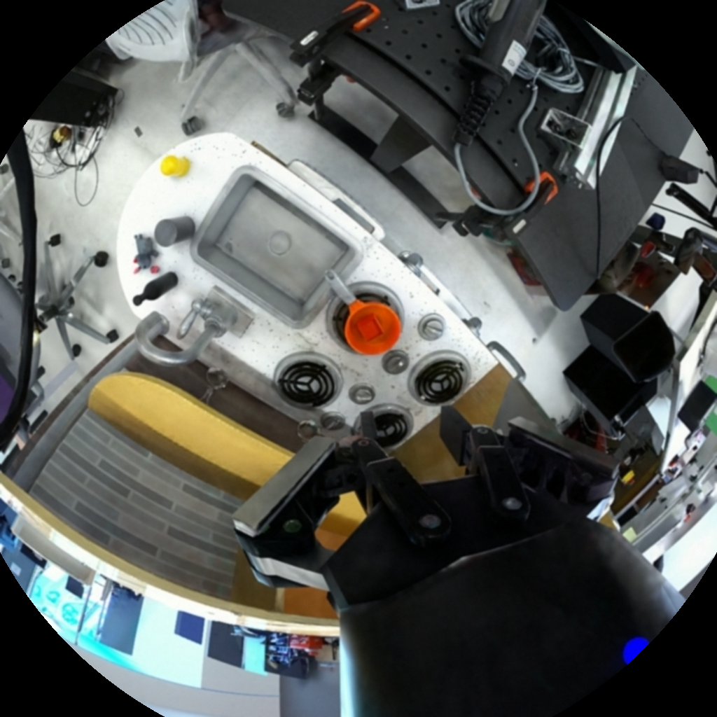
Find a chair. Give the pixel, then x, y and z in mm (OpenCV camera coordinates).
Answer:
(194,121), at (-553, -799, 589)

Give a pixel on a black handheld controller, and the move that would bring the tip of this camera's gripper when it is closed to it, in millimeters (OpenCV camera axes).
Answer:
(489, 75), offset (90, -297, -26)

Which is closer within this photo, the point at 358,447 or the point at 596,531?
the point at 596,531

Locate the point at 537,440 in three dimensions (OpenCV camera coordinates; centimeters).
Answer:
(7.7, 3.5, 10.1)

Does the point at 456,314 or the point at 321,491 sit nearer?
the point at 321,491

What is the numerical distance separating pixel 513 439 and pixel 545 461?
0.75 inches

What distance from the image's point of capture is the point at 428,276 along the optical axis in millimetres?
575

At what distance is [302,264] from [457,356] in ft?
1.107

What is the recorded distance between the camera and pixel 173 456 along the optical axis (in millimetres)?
288

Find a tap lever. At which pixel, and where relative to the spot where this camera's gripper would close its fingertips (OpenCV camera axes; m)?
(201, 309), offset (-0.278, -0.117, 0.225)

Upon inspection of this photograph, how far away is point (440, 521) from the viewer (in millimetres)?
63

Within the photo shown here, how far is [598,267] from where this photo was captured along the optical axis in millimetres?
254

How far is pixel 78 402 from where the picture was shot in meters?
0.228

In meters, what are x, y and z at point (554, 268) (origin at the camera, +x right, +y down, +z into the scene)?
(0.251, -0.115, 0.286)

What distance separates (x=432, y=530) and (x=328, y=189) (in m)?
0.557

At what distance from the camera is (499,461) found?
3.43 inches

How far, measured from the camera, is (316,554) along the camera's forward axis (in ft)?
0.218

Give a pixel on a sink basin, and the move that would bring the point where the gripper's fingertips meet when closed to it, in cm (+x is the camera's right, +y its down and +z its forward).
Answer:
(264, 234), offset (-19.8, -26.2, 28.4)

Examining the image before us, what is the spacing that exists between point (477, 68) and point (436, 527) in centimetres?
33.2

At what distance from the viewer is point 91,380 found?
0.864 ft
